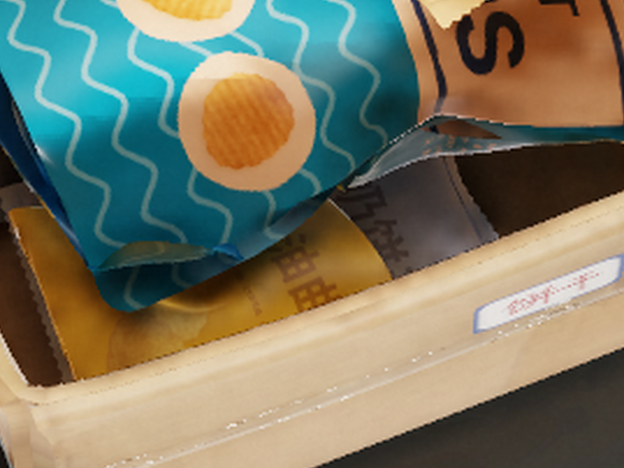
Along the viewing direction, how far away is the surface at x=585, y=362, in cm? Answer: 109.7 cm
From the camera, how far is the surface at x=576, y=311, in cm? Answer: 101.1 cm
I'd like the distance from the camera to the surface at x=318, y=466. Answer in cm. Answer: 108.8 cm
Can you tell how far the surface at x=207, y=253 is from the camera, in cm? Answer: 102.8 cm
